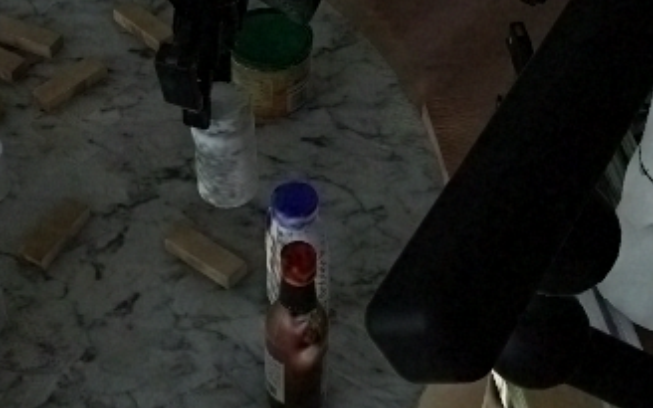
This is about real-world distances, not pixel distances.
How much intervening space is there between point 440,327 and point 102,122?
38.47 inches

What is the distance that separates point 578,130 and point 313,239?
65.2 centimetres

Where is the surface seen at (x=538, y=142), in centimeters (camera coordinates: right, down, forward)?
(5.8, -1.7, 34.9)

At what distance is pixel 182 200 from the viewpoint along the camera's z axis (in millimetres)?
1181

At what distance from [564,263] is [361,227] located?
30.84 inches

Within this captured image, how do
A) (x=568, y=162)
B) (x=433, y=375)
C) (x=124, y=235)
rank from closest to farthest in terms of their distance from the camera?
(x=433, y=375) < (x=568, y=162) < (x=124, y=235)

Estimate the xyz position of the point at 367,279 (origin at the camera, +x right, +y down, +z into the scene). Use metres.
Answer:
(0.036, 0.067, 1.120)

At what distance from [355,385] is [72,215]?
1.000ft

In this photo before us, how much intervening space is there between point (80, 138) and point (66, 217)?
0.399 ft

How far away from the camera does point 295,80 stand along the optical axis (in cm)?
123.6

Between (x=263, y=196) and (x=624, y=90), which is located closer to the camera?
(x=624, y=90)

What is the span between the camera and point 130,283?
1.110 meters

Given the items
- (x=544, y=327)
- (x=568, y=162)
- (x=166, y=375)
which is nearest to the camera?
(x=568, y=162)

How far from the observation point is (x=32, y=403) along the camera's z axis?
3.347 ft

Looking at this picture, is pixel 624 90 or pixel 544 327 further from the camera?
pixel 544 327

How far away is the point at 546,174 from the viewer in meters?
0.345

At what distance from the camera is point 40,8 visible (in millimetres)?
1371

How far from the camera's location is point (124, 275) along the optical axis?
1116 millimetres

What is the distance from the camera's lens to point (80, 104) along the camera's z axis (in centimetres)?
126.9

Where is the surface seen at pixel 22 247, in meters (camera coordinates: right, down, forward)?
(-0.266, 0.038, 1.114)

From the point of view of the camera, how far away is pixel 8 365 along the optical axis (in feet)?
3.430

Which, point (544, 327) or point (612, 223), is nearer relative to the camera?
point (612, 223)

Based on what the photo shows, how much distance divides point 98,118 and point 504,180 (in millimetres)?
958
